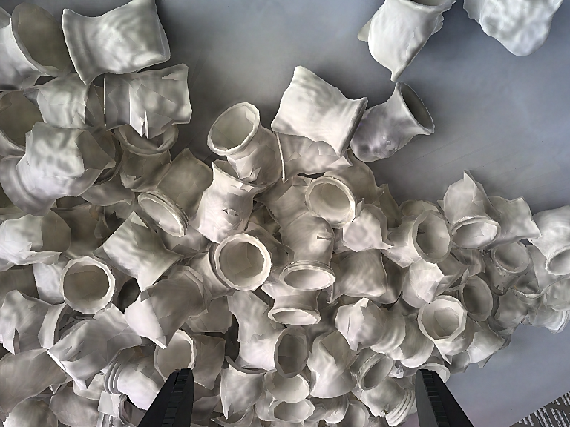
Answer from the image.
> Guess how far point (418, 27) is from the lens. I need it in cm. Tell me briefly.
That's 17.6 cm.
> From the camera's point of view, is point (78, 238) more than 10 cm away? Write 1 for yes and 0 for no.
1
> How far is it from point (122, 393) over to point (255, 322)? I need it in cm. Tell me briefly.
They're about 7.5 cm apart.
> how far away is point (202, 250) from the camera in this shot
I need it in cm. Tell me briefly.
Around 24.3 cm.
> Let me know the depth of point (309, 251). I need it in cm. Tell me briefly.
22.6 cm or so.
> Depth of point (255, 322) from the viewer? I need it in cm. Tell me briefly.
About 25.0 cm.
